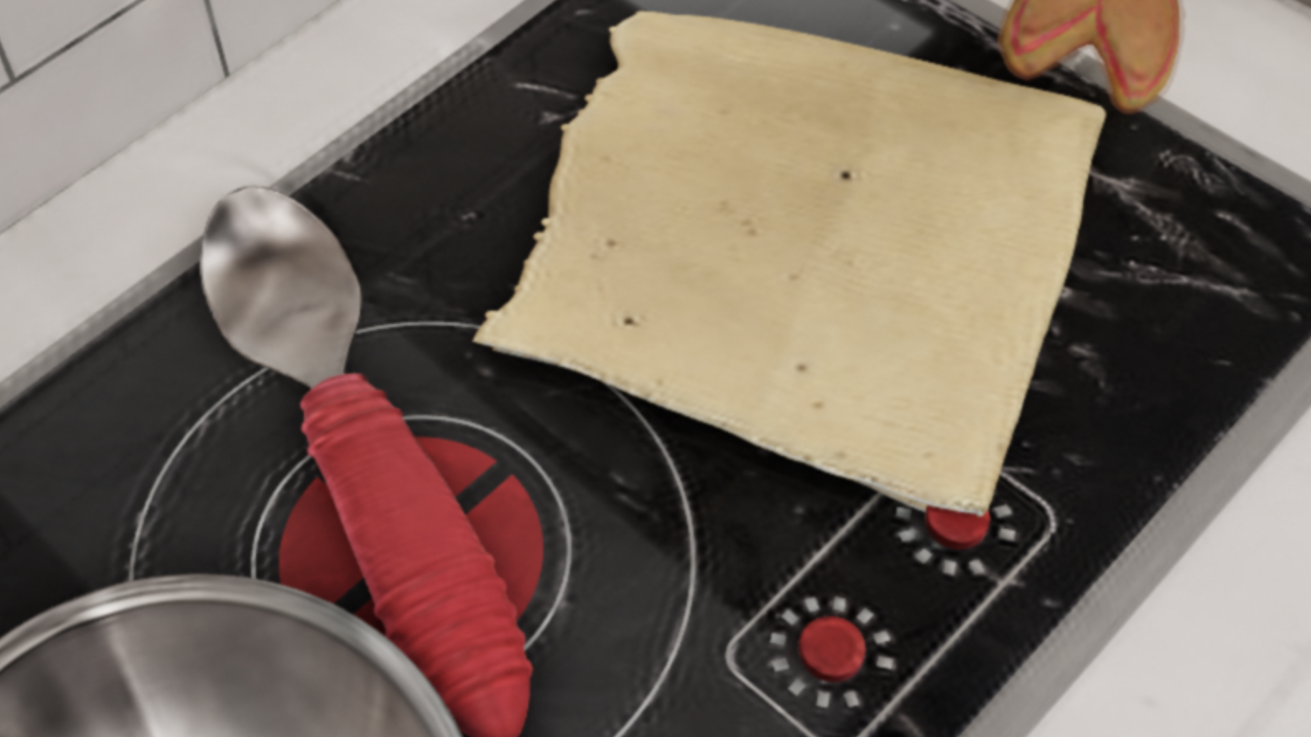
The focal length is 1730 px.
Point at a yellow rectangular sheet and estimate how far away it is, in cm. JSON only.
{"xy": [740, 299], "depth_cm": 35.5}
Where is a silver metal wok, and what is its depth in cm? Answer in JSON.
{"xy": [55, 736], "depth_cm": 30.0}
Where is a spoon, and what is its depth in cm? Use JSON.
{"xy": [443, 582], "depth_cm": 31.0}
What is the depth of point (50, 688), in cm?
29.8
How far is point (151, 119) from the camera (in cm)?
40.5
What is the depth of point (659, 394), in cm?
34.2
